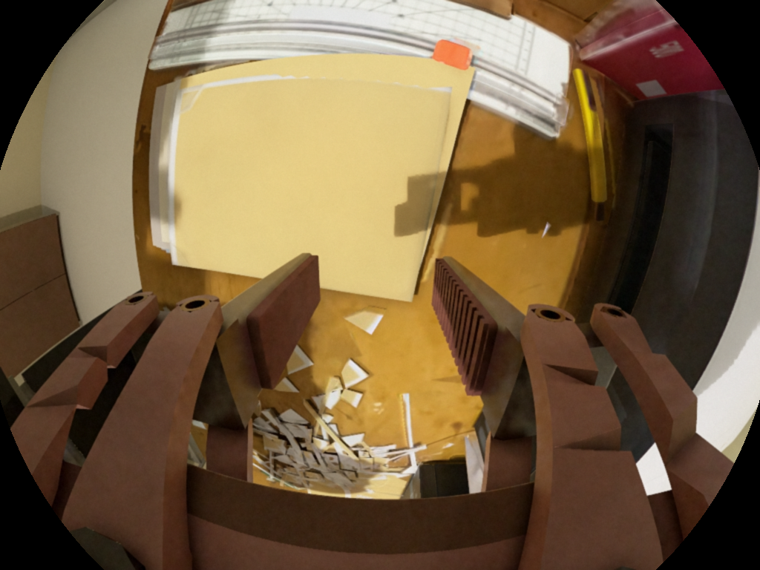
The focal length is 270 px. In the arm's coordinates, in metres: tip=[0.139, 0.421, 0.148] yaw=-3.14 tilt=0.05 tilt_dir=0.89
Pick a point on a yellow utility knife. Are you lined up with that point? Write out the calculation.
Yellow utility knife: pixel (600, 185)
Spot straight below the gripper: (383, 238)
Gap right in the picture ≈ 0.170 m
Gap up in the picture ≈ 0.058 m
Picture right, in the arm's axes = (cos(yaw), sin(yaw)) = (cos(-3.14), sin(-3.14)) = (-1.000, -0.002)
Picture up, in the arm's axes = (-sin(yaw), cos(yaw)) = (0.002, -1.000)
Move = gap right × picture right + gap up × picture up = 0.170 × (-1.000, -0.002) + 0.058 × (0.002, -1.000) = (-0.170, -0.058) m
Goal = tip + move = (0.139, 0.421) + (-0.170, -0.058) = (-0.031, 0.363) m
Distance to move = √((-0.170)² + (-0.058)²) = 0.180 m
Lined up (within 0.02 m)? 0.180 ≥ 0.02, so no
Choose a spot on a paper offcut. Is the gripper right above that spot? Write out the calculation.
Paper offcut: pixel (372, 314)
Spot straight below the gripper: (383, 238)
Gap right in the picture ≈ -0.007 m
Gap up in the picture ≈ -0.062 m
Picture right, in the arm's axes = (cos(yaw), sin(yaw)) = (cos(-3.14), sin(-3.14)) = (-1.000, -0.002)
Picture up, in the arm's axes = (-sin(yaw), cos(yaw)) = (0.002, -1.000)
Move = gap right × picture right + gap up × picture up = -0.007 × (-1.000, -0.002) + (-0.062) × (0.002, -1.000) = (0.007, 0.062) m
Goal = tip + move = (0.139, 0.421) + (0.007, 0.062) = (0.146, 0.483) m
Distance to move = √(0.007² + 0.062²) = 0.062 m
Lined up (within 0.02 m)? 0.062 ≥ 0.02, so no
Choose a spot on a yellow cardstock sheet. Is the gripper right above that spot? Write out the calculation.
Yellow cardstock sheet: pixel (307, 159)
Spot straight below the gripper: (383, 238)
Gap right in the picture ≈ -0.052 m
Gap up in the picture ≈ 0.054 m
Picture right, in the arm's axes = (cos(yaw), sin(yaw)) = (cos(-3.14), sin(-3.14)) = (-1.000, -0.002)
Picture up, in the arm's axes = (-sin(yaw), cos(yaw)) = (0.002, -1.000)
Move = gap right × picture right + gap up × picture up = -0.052 × (-1.000, -0.002) + 0.054 × (0.002, -1.000) = (0.052, -0.054) m
Goal = tip + move = (0.139, 0.421) + (0.052, -0.054) = (0.191, 0.367) m
Distance to move = √(0.052² + (-0.054)²) = 0.075 m
Lined up (within 0.02 m)? 0.075 ≥ 0.02, so no
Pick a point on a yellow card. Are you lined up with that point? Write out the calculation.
Yellow card: pixel (312, 69)
Spot straight below the gripper: (383, 238)
Gap right in the picture ≈ -0.050 m
Gap up in the picture ≈ 0.120 m
Picture right, in the arm's axes = (cos(yaw), sin(yaw)) = (cos(-3.14), sin(-3.14)) = (-1.000, -0.002)
Picture up, in the arm's axes = (-sin(yaw), cos(yaw)) = (0.002, -1.000)
Move = gap right × picture right + gap up × picture up = -0.050 × (-1.000, -0.002) + 0.120 × (0.002, -1.000) = (0.050, -0.120) m
Goal = tip + move = (0.139, 0.421) + (0.050, -0.120) = (0.189, 0.301) m
Distance to move = √(0.050² + (-0.120)²) = 0.130 m
Lined up (within 0.02 m)? 0.130 ≥ 0.02, so no
